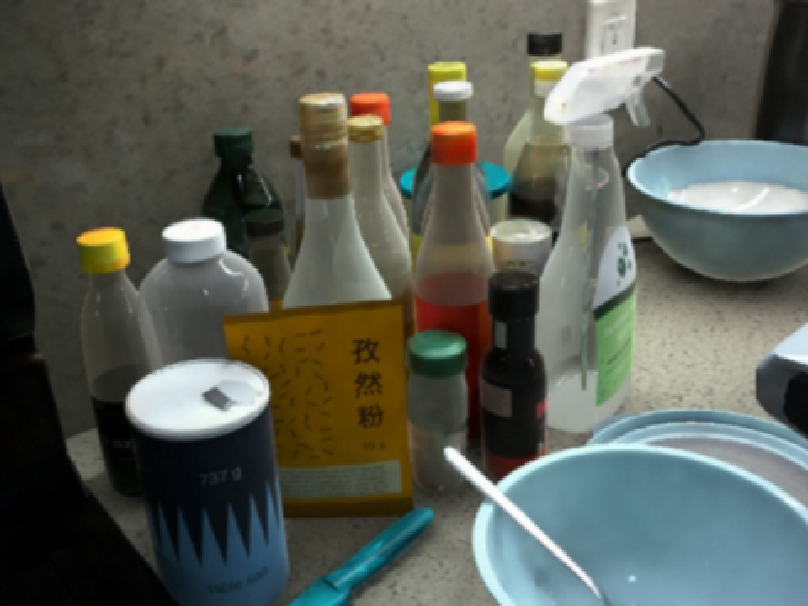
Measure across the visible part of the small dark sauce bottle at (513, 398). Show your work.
True size ≈ 4.5 cm
Opposite edges: (479, 398), (546, 398)
Apparent size = 546 - 479 = 67 px
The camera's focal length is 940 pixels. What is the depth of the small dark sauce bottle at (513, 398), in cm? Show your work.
Distance from the camera = focal length * true size / apparent size = 940 * 4.5 / 67 = 63.1 cm
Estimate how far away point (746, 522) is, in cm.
53.9
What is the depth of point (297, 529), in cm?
65.7
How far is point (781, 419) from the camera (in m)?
0.279
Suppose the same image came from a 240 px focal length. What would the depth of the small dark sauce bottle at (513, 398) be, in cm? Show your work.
Distance from the camera = focal length * true size / apparent size = 240 * 4.5 / 67 = 16.1 cm
